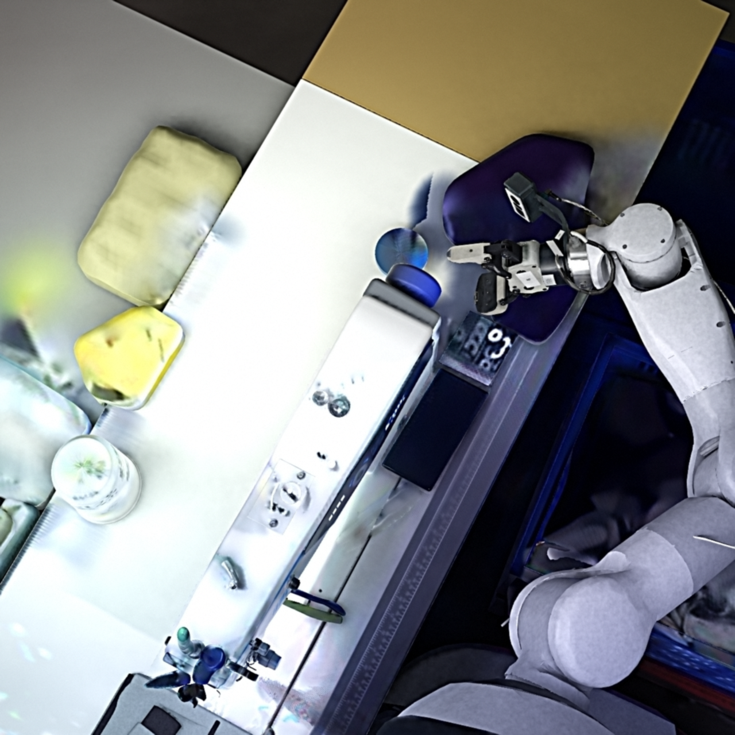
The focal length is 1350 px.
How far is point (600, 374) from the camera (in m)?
2.033
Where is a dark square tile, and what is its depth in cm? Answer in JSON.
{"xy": [483, 350], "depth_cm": 189.6}
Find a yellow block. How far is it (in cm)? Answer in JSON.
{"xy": [125, 376], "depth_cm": 185.2}
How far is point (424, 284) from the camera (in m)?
1.736
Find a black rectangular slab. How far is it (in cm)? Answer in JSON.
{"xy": [440, 407], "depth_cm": 187.0}
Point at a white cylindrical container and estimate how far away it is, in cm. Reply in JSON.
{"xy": [88, 468], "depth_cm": 170.9}
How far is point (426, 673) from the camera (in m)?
2.175
